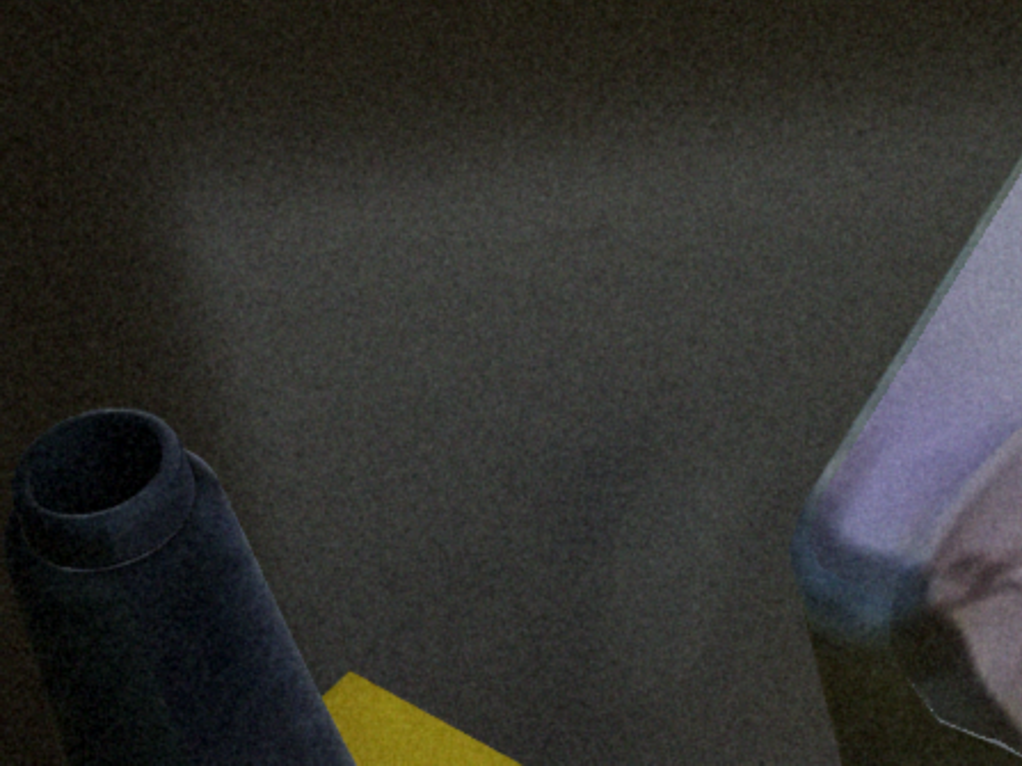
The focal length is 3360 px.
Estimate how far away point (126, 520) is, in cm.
66.9
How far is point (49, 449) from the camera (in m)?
0.688
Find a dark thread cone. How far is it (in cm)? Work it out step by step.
Position in the image: (154, 547)
Edge pixels: (36, 676), (260, 568)
Size in the image = √((260 - 36)² + (676 - 568)²) = 249 px
Physical size ≈ 5.1 cm
Distance = focal length · physical size / size in the image = 3360 · 5.1 / 249 = 68.8 cm
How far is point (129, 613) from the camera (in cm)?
67.5
